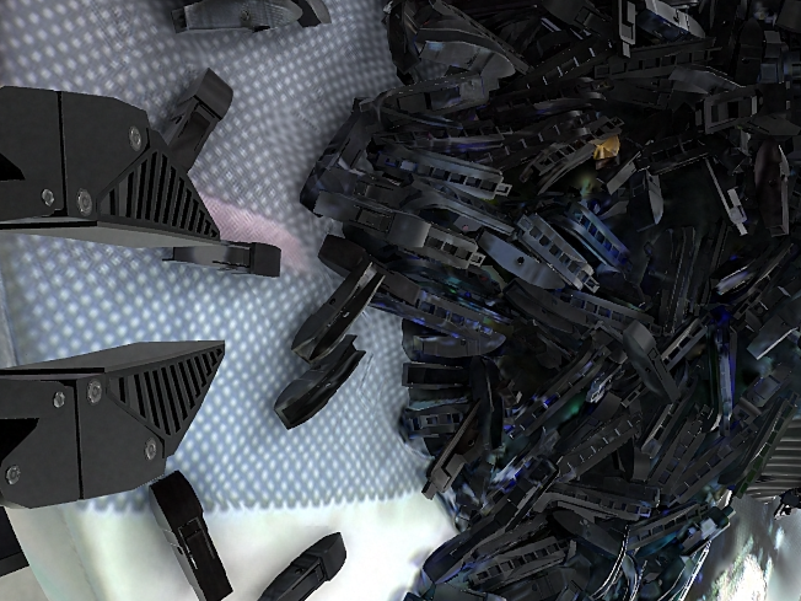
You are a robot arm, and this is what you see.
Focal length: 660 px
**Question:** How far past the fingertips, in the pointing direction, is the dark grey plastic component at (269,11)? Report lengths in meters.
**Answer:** Roughly 0.073 metres.

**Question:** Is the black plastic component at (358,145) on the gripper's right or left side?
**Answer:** My answer: right.

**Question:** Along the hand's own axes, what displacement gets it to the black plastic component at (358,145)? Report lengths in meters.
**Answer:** Using the gripper's own axes, the move from the fingertips to the black plastic component at (358,145) is 0.037 metres to the right, 0.067 metres up and 0.107 metres forward.

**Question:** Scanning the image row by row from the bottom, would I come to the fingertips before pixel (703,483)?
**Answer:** No.

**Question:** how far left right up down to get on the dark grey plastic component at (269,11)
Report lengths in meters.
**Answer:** 0.007 metres to the right and 0.114 metres up.

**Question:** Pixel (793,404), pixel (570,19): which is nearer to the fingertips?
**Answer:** Go with pixel (570,19).

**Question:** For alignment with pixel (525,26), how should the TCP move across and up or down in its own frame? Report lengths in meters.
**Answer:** Jog 0.118 metres to the right and 0.141 metres up.

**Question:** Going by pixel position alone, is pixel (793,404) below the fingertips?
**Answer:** Yes.

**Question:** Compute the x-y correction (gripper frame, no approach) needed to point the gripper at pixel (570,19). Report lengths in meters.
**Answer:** In the gripper frame, pointing the fingers straight at pixel (570,19) calls for a shift of 0.140 metres to the right and 0.139 metres up.

